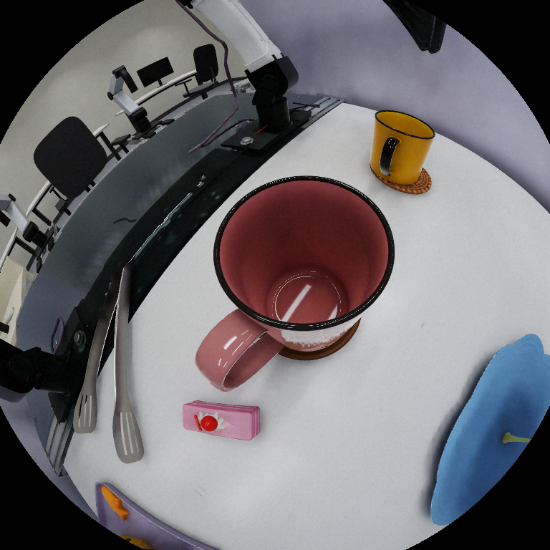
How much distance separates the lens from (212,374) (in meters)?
0.08

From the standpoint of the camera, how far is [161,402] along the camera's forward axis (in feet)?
0.60

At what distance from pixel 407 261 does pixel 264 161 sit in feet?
0.90

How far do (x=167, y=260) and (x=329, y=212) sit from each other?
0.752 feet

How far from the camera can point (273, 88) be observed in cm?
25.0

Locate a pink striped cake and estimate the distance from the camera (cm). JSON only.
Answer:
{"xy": [213, 416], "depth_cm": 14.2}

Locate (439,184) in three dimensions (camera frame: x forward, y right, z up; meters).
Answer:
(0.253, 0.276, 0.152)

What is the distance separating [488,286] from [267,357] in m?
0.29

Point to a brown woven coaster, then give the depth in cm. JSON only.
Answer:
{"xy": [425, 178], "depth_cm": 25.3}

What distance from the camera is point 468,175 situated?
0.838 ft

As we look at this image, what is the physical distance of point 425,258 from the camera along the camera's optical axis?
20.7 centimetres

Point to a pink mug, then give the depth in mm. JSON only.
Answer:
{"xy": [311, 273], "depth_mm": 208}

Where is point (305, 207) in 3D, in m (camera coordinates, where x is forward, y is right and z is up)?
(0.134, 0.020, 0.045)

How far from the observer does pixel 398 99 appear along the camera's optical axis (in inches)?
13.46

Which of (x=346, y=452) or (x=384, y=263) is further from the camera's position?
(x=346, y=452)

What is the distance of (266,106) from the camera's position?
0.968 feet

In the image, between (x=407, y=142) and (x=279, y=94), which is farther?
(x=279, y=94)

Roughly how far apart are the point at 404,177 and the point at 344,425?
316mm

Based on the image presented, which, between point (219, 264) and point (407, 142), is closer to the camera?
point (219, 264)

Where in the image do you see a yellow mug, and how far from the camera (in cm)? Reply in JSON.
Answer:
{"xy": [392, 160], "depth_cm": 22.3}

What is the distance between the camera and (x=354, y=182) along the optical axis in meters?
0.27
